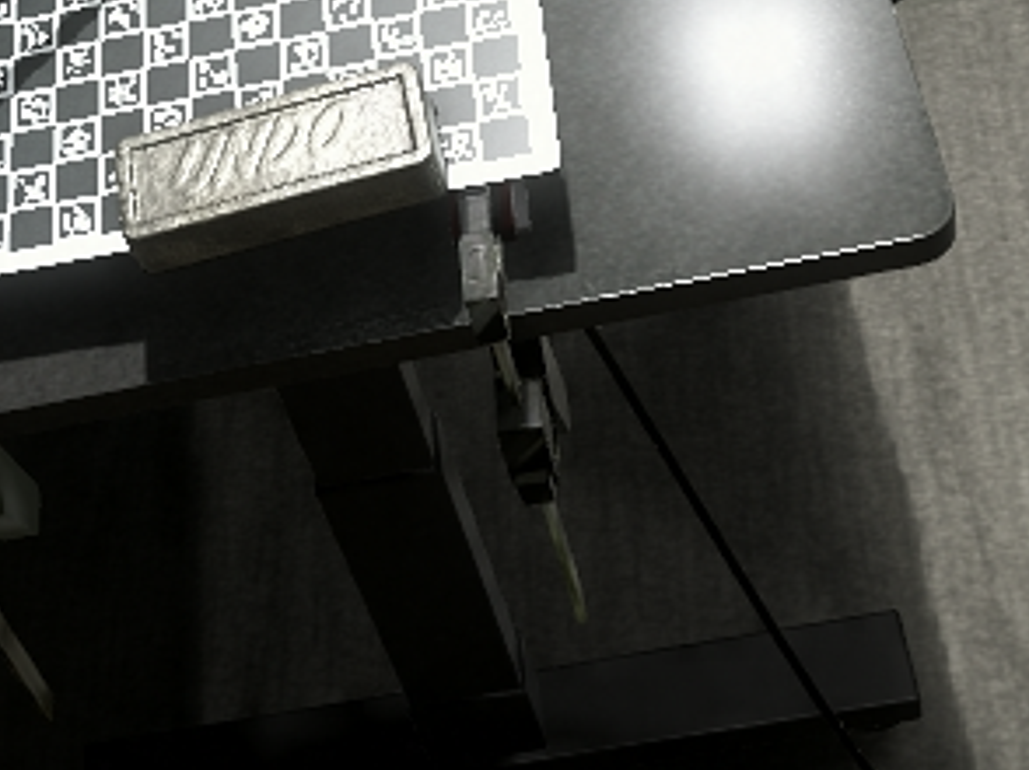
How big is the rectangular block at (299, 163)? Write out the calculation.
Physical size ≈ 13.0 cm
Endpoints: (119, 211), (440, 126)
Apparent size = √((440 − 119)² + (211 − 126)²) = 332 px
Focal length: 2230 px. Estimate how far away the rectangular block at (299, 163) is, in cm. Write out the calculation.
Depth = focal length × physical size / apparent size = 2230 × 13.0 / 332 = 87.3 cm
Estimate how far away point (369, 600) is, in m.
1.363
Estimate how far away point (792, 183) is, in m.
0.904
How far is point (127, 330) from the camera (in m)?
0.938
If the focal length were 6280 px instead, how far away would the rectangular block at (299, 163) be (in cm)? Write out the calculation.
Depth = focal length × physical size / apparent size = 6280 × 13.0 / 332 = 245.9 cm
